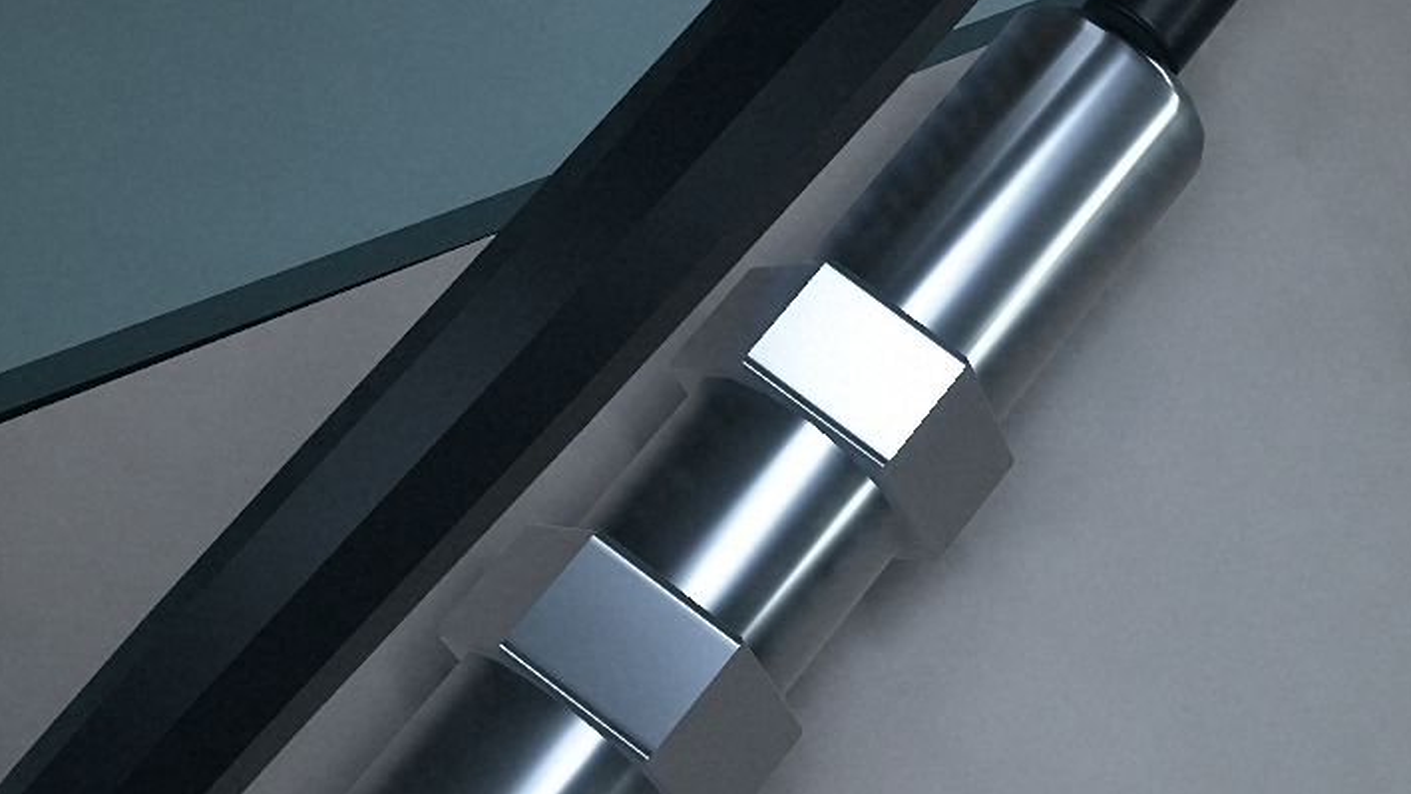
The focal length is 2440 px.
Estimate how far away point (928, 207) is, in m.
0.194
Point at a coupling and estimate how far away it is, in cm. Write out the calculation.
Location: (842, 351)
Edge pixels: (519, 535), (791, 747)
Span in pixels = √((791 - 519)² + (747 - 535)²) = 345 px
Physical span ≈ 2.6 cm
Distance = focal length × physical span / span in pixels = 2440 × 2.6 / 345 = 18.4 cm
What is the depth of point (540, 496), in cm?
20.4
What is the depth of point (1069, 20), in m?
0.202
